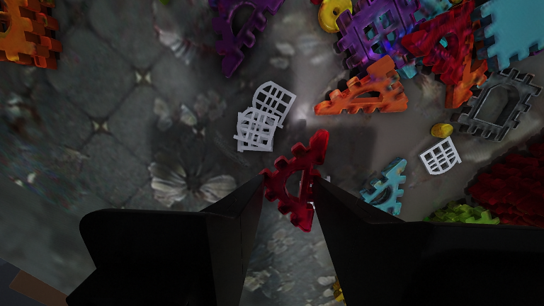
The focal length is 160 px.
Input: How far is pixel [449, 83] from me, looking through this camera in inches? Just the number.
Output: 5.1
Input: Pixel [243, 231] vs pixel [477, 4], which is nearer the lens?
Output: pixel [243, 231]
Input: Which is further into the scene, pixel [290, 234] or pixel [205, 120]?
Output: pixel [290, 234]
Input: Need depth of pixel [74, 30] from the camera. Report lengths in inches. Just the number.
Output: 4.6
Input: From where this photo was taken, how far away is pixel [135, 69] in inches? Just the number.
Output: 4.9
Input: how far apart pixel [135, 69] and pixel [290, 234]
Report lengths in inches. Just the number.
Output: 7.9
